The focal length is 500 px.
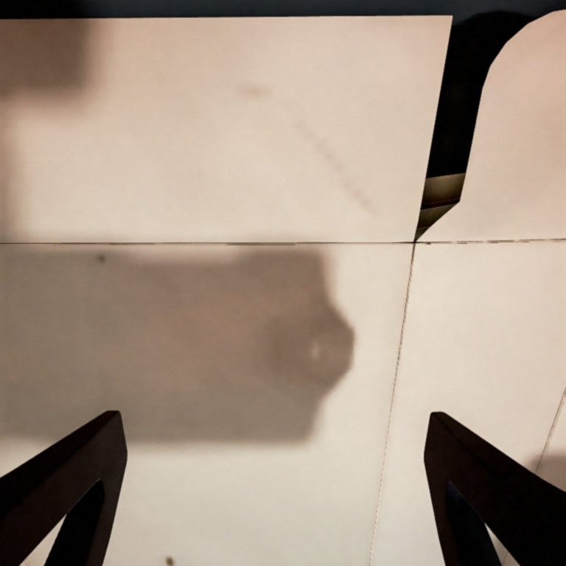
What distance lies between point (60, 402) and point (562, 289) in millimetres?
151

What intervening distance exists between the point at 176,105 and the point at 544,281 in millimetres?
104

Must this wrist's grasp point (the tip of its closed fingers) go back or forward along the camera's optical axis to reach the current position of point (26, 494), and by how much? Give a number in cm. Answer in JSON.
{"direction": "back", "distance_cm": 4.1}

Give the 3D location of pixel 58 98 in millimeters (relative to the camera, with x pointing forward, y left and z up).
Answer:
(108, 48, 40)

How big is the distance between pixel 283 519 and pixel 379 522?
0.115 feet

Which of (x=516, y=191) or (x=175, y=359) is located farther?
(x=175, y=359)

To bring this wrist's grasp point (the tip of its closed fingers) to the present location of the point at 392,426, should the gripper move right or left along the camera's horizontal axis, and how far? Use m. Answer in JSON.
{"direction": "right", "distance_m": 0.037}

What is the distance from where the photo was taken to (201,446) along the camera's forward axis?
0.17 metres

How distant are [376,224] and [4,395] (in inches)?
4.89

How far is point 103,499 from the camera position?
0.329 feet

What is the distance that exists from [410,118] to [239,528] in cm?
15.5

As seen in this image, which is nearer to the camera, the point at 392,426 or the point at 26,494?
the point at 26,494

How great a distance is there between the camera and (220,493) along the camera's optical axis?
0.18 m

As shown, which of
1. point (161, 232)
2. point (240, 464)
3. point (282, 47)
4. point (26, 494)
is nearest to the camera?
point (26, 494)

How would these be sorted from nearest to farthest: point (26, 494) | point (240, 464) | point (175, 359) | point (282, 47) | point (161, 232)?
point (26, 494) → point (282, 47) → point (161, 232) → point (175, 359) → point (240, 464)

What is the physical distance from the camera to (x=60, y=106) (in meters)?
0.11

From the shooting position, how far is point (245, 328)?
5.61 inches

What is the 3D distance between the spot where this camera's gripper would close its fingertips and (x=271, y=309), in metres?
0.04

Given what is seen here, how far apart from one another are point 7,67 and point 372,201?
0.278ft

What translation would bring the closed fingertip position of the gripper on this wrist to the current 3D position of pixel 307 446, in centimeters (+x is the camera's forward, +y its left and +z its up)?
(5.2, -1.0, -2.0)

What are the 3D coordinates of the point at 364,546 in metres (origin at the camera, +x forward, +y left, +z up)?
(0.191, -0.031, -0.100)

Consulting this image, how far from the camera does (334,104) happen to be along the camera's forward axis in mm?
108

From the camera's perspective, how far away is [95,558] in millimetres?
97

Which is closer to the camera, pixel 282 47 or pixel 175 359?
pixel 282 47

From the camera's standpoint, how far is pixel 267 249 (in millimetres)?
130

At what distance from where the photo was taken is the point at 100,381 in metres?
0.15

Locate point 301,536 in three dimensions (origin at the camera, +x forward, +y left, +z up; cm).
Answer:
(18.8, -0.7, -9.5)
